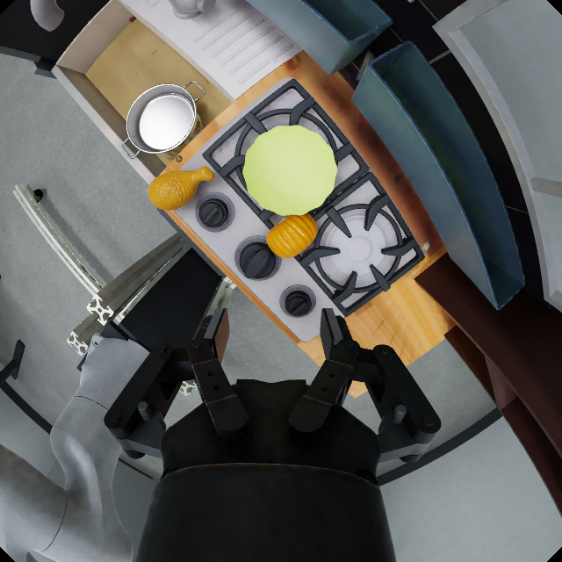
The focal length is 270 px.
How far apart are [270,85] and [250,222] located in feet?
0.60

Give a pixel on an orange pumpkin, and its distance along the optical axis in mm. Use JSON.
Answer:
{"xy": [290, 241], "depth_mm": 299}

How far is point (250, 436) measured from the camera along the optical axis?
8.3 cm

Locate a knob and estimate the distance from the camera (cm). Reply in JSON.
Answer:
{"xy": [250, 266], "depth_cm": 33.4}

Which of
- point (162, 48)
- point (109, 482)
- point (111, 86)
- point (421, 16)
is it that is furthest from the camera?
point (111, 86)

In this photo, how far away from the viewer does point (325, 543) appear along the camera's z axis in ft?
0.11

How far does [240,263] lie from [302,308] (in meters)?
0.10

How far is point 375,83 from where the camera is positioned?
149 millimetres

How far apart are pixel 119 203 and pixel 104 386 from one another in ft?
2.62

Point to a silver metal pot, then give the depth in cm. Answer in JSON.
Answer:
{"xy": [162, 126], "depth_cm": 32.6}

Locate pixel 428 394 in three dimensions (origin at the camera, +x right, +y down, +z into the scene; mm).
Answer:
(865, 669, 1306)

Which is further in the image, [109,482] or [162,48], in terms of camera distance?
[162,48]

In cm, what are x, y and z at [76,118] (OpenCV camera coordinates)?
(-82.9, -66.1, 71.2)

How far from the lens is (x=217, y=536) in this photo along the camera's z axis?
3.4 centimetres

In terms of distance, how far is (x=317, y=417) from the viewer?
83mm

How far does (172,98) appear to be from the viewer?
1.027 ft

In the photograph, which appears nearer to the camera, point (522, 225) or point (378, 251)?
point (522, 225)

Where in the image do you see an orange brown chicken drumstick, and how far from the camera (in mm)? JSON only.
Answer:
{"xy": [180, 194], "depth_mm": 279}

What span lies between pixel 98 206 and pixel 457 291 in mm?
1167

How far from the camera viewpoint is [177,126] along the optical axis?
1.080 feet

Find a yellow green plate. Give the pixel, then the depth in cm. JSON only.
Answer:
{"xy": [296, 174], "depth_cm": 28.8}

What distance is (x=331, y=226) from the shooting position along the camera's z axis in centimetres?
33.6
